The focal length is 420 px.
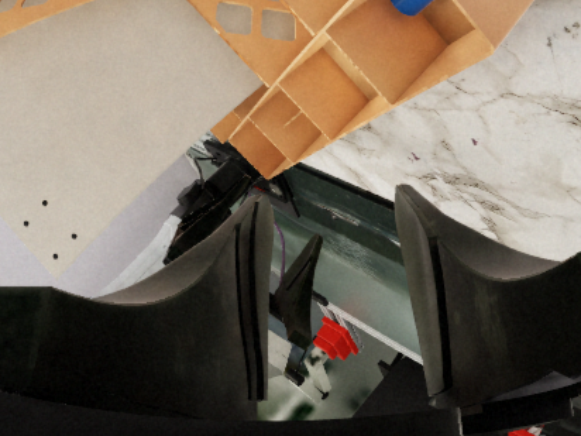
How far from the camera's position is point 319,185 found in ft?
1.959

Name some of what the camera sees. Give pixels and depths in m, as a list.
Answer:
- orange desk organizer (372, 61): 0.227 m

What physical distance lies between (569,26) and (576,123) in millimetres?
74

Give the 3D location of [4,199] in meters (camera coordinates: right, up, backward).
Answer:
(-0.233, 0.011, -0.288)

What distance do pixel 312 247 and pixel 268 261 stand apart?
266mm

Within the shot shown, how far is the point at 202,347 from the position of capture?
82 mm

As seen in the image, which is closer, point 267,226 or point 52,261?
point 267,226

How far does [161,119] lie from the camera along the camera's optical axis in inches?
12.55

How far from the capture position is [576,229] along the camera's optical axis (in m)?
0.304

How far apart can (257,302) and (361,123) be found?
0.555 feet

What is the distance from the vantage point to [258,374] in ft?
0.396

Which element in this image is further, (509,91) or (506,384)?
(509,91)

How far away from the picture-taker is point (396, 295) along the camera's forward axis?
2.305 ft

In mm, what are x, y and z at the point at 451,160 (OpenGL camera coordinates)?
(147, 52, -360)

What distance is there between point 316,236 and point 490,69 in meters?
0.229

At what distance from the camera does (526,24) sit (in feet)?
0.696

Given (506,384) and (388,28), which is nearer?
(506,384)

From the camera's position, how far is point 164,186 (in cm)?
96.2
